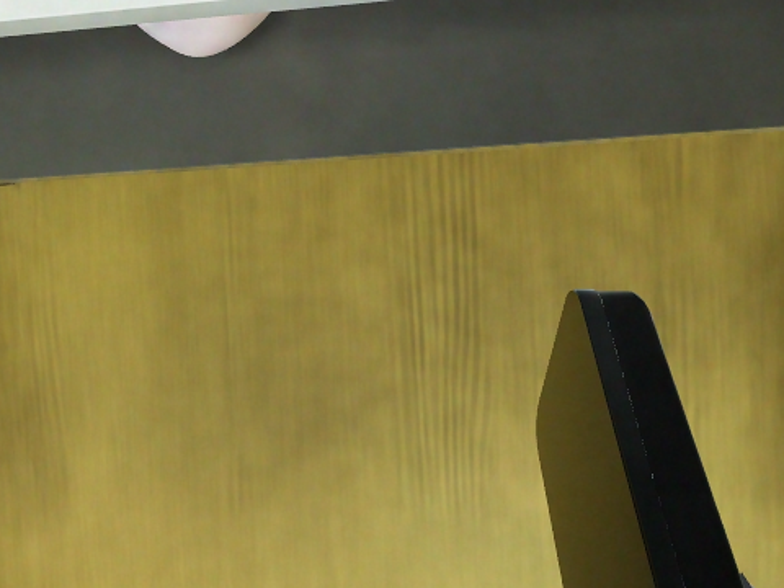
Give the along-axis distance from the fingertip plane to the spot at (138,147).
12.9 inches ahead.
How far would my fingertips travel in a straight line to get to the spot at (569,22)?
Distance is 15.5 inches.
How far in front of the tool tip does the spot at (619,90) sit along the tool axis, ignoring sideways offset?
12.5 inches from the fingertips.
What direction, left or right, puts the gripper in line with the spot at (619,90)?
Right.
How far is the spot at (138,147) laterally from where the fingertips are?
3.6 inches left, roughly.
